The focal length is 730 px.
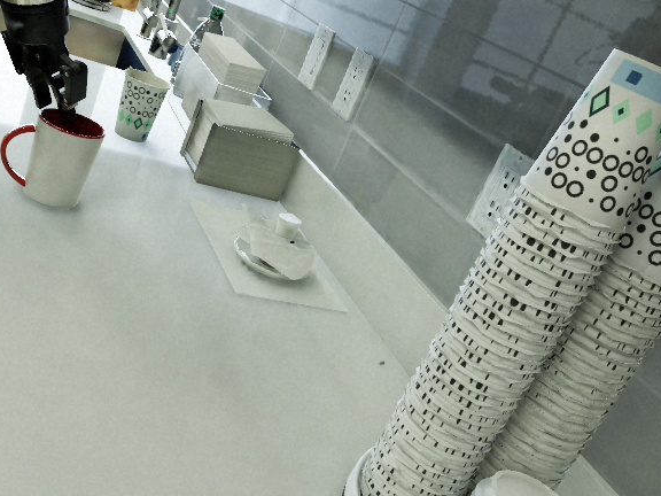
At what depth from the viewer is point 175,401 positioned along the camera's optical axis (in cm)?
71.4

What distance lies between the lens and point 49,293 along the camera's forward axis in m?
0.789

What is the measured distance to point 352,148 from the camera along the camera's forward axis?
1.206 m

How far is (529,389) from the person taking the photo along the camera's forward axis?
64.3cm

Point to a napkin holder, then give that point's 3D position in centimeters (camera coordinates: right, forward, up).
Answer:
[233, 155], at (-17.0, 128.0, 16.2)

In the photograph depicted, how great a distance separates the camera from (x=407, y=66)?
111.5cm

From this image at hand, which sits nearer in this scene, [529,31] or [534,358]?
[534,358]

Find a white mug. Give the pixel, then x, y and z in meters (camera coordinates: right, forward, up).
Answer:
[61, 186], at (-0.356, 0.954, 0.081)

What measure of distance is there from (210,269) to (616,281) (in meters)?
0.566

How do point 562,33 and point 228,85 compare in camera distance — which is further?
point 228,85

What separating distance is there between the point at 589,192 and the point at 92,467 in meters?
0.444

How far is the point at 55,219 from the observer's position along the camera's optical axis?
94.4cm

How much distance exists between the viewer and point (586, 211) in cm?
54.4

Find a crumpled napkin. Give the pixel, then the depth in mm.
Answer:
(259,231), 1041 mm

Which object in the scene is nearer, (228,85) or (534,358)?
(534,358)

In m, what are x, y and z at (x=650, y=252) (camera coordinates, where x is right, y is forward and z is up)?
(0.248, 0.581, -0.003)

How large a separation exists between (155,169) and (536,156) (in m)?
0.671

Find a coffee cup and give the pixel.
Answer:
(145, 110)

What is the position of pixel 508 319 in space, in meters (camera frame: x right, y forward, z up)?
(0.139, 0.578, -0.056)

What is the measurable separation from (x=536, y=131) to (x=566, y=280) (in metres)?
0.351

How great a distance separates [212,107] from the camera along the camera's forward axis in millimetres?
1315
